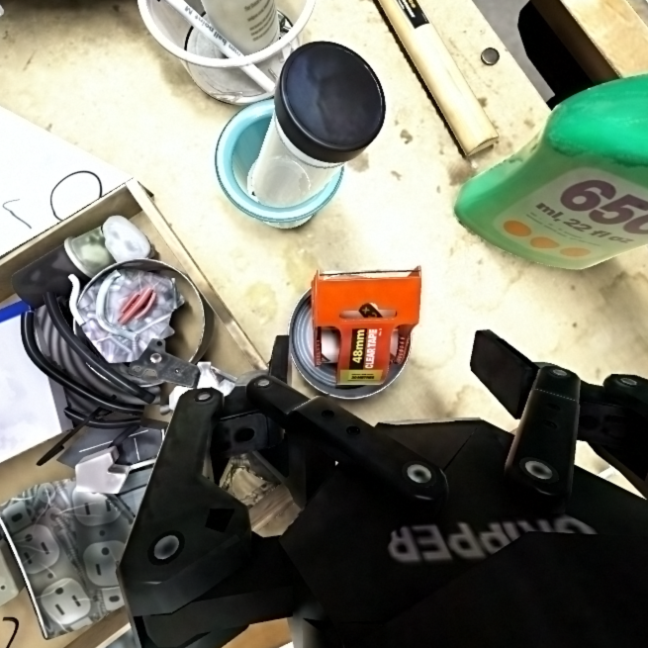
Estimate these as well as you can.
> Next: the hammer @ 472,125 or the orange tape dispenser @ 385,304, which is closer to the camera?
The orange tape dispenser.
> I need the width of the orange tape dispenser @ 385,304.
About 6.0 centimeters.
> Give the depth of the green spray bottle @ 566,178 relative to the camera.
About 18.5 centimeters.
